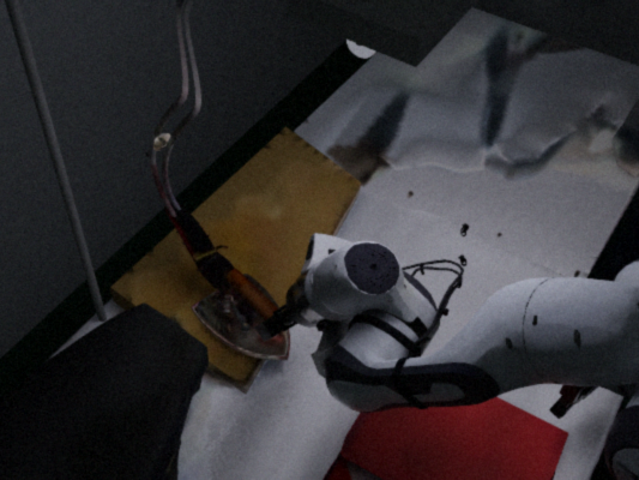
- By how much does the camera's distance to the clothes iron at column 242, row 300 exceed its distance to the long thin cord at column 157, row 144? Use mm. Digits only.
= 267
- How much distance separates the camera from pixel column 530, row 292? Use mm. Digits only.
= 757
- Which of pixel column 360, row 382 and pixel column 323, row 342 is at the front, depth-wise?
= pixel column 360, row 382
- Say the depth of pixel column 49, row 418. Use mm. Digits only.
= 1043
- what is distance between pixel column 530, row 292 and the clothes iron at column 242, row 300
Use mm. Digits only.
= 720
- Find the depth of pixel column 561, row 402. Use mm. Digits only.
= 1229
